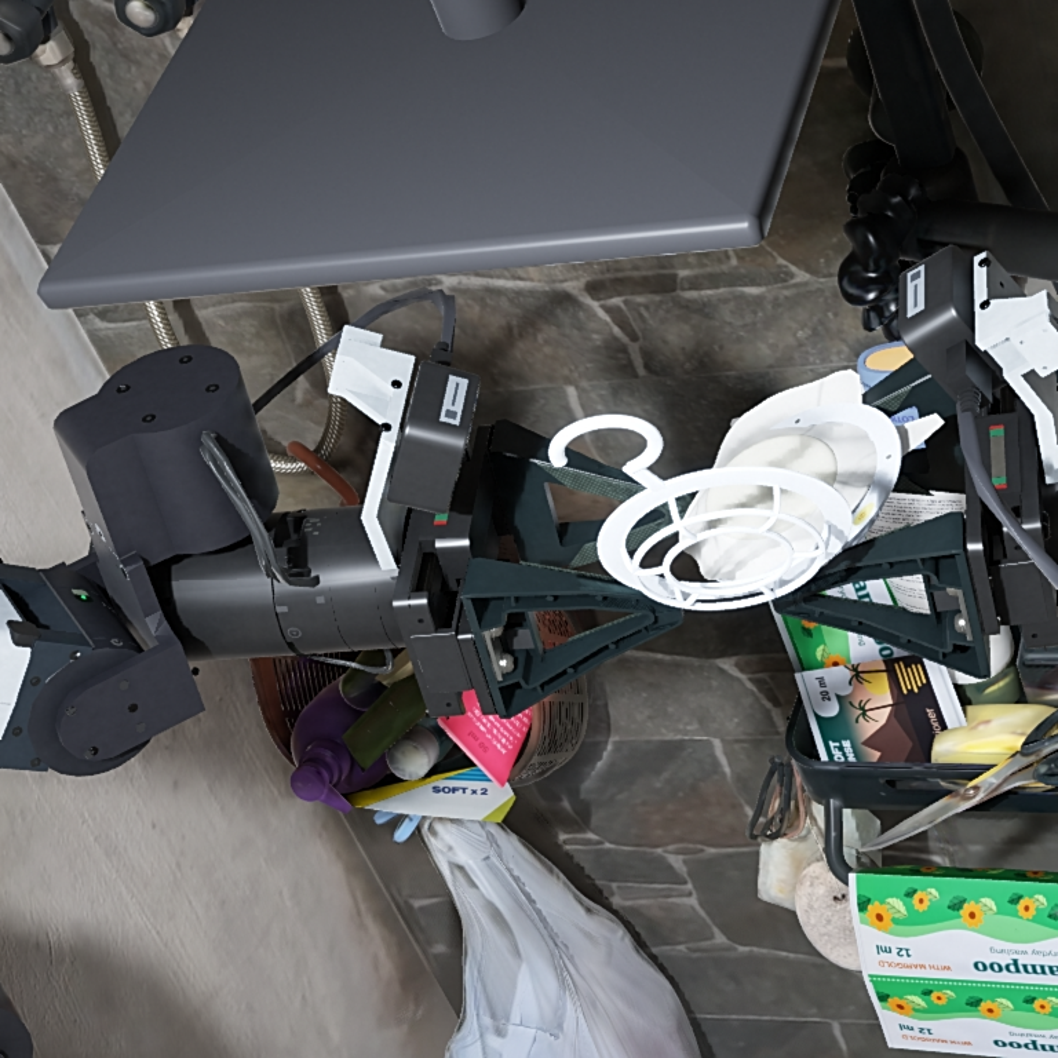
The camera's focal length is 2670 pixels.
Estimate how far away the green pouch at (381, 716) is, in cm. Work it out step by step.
Real size ≈ 2.6 cm
Opposite edges: (370, 705), (402, 736)
Size in pixels = √((402 - 370)² + (736 - 705)²) = 45 px
Depth = focal length × real size / size in pixels = 2670 × 2.6 / 45 = 154.3 cm
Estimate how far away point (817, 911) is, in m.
1.58
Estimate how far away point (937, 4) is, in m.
1.16
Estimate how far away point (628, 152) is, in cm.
72.8
